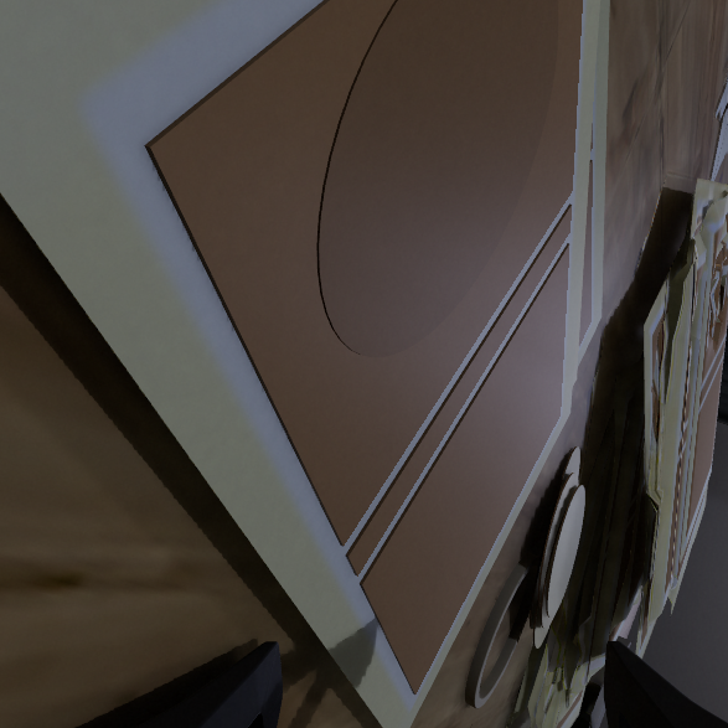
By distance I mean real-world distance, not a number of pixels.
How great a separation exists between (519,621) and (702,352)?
208mm

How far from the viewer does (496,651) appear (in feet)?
1.377

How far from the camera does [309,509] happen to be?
141 mm

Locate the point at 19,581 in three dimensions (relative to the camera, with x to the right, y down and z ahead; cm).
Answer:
(-4.4, 2.8, 10.1)

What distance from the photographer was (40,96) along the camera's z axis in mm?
71

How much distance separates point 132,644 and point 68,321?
0.060 metres

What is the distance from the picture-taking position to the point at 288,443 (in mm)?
127

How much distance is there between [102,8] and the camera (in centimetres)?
7.2

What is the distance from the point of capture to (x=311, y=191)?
10.7 centimetres

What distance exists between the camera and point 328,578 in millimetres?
159

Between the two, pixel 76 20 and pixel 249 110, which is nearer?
pixel 76 20

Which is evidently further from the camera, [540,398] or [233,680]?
[540,398]

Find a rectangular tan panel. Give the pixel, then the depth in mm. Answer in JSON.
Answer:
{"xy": [398, 205], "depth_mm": 129}

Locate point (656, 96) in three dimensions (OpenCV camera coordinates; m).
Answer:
(0.134, -0.123, 0.318)

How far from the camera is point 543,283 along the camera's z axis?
8.86 inches

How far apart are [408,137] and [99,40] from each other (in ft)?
0.200

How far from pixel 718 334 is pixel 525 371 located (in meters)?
0.351
